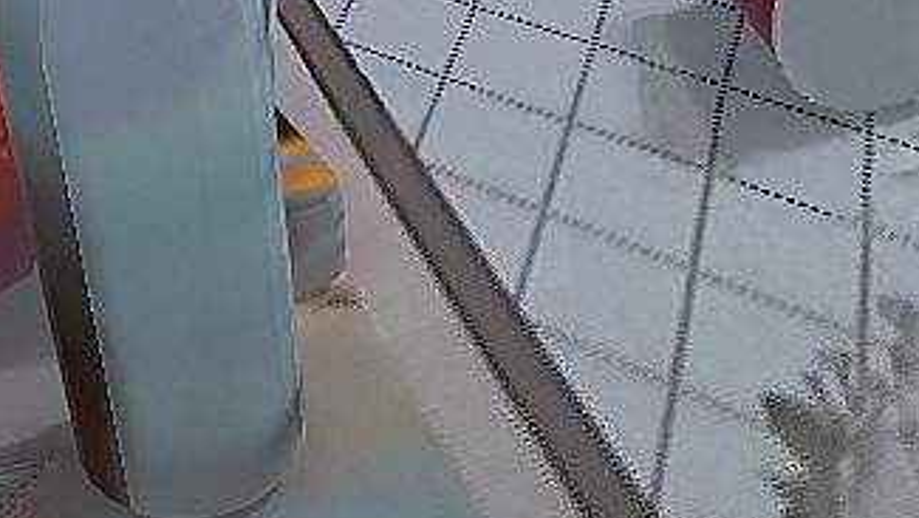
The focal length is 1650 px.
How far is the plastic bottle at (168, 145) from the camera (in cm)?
44.7
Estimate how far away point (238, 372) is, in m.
0.476
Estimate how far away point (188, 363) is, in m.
0.467
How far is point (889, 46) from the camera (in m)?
0.675
